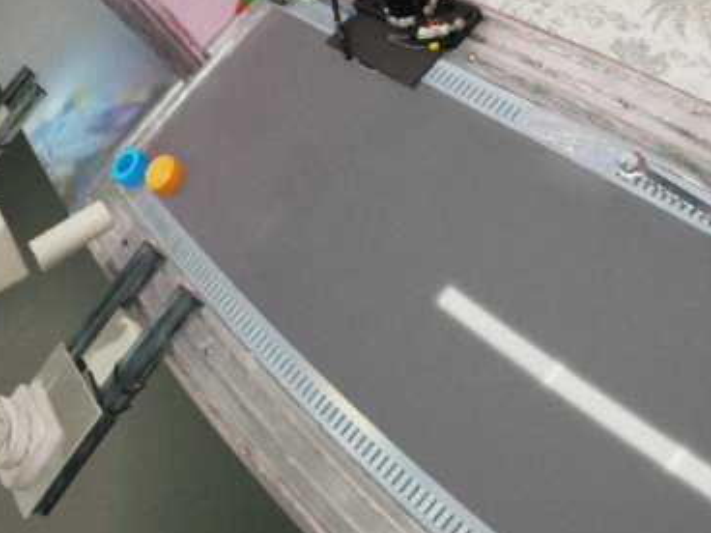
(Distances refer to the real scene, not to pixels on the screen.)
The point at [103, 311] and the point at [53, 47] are 31.1 inches apart.
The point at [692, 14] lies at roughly 26.5 inches from the camera.
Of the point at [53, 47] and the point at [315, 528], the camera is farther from the point at [53, 47].
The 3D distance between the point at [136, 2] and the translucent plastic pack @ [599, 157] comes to 26.7 inches.
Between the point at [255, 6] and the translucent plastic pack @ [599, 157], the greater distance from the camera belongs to the point at [255, 6].
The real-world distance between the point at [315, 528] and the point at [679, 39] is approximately 25.8 inches.
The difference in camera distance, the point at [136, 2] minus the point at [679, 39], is 9.2 inches.
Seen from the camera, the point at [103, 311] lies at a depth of 34.4 inches.
